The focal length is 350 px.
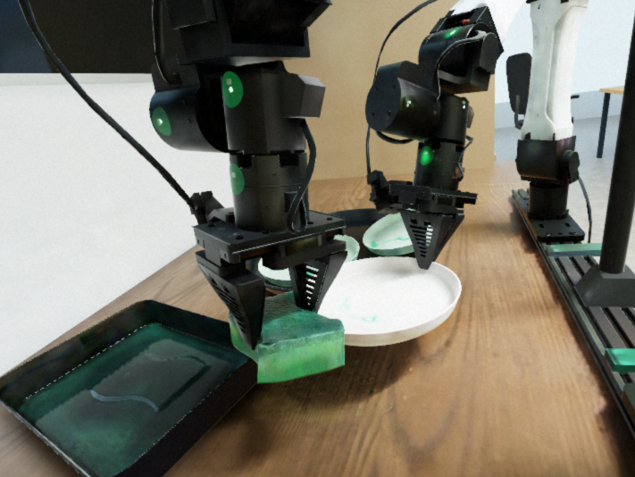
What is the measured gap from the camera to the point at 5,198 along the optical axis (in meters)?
0.56

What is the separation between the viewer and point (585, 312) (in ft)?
1.20

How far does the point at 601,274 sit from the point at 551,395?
0.16 m

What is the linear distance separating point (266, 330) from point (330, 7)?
1085mm

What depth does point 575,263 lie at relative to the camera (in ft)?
1.50

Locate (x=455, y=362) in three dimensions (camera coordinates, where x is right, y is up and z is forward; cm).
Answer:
(15.4, -13.7, 36.4)

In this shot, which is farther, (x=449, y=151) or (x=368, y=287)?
(x=368, y=287)

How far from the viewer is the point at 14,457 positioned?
0.40 meters

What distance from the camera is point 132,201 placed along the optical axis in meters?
0.74

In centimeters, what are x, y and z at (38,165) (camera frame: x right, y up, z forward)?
(-41.0, 10.8, 59.9)

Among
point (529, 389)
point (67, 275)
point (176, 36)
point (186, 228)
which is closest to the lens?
point (529, 389)

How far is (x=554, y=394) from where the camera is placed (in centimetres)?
29.9

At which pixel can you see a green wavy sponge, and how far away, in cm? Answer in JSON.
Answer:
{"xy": [302, 339], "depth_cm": 25.7}

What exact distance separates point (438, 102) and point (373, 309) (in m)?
0.23

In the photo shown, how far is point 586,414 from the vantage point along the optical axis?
274 mm

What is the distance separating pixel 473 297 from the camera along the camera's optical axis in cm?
46.2

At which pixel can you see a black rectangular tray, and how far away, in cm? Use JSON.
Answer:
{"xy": [126, 391], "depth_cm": 43.5}

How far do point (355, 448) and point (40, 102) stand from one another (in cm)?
66.7

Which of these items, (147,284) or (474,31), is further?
(147,284)
